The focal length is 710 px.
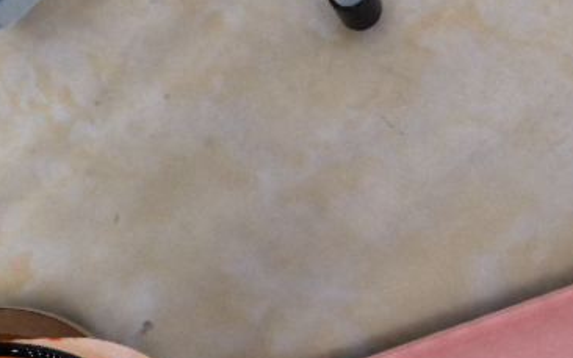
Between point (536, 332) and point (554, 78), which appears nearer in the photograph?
point (536, 332)

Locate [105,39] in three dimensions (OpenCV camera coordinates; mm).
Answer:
(-76, -59, 293)

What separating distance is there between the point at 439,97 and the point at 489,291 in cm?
8.2

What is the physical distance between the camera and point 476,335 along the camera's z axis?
0.280m

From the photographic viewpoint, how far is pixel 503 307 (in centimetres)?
29.4

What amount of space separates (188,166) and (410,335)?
11.1cm

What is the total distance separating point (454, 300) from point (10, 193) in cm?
18.4

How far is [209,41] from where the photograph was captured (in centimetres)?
29.8

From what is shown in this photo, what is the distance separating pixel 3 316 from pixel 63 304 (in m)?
0.024

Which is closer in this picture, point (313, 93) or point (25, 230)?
point (25, 230)

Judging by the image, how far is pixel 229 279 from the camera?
0.929ft

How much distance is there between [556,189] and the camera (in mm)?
304

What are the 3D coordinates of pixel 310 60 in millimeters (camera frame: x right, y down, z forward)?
(10, -50, 302)

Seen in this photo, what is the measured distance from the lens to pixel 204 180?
28.8 cm

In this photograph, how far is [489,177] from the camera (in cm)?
30.2

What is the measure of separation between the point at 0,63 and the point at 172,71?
0.236 ft

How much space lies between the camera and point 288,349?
0.281m

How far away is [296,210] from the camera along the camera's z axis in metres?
0.291

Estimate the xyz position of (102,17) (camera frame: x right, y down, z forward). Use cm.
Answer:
(-7.8, -6.8, 29.4)

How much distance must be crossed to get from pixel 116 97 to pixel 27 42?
1.76 inches
